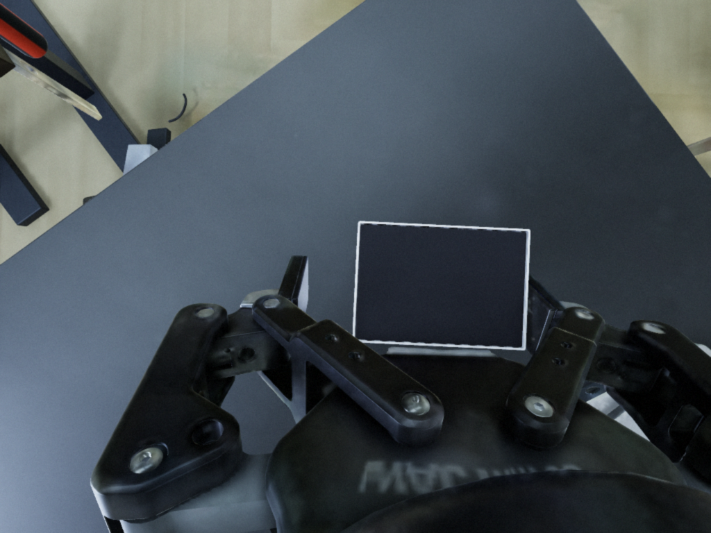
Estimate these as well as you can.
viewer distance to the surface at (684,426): 3.9 inches
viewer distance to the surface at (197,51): 40.5 inches
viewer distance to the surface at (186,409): 3.0 inches
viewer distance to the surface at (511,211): 11.6 inches
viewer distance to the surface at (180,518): 2.6 inches
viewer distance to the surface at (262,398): 11.3 inches
